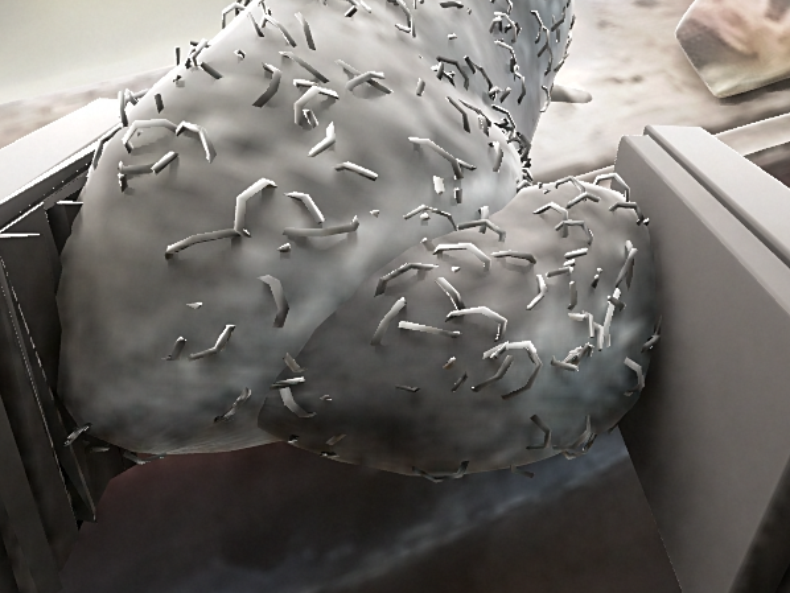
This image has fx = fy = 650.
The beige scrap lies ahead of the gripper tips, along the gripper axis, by 95 mm.
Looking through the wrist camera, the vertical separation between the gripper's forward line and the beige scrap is 12 mm up.
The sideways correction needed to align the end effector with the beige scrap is 82 mm right.
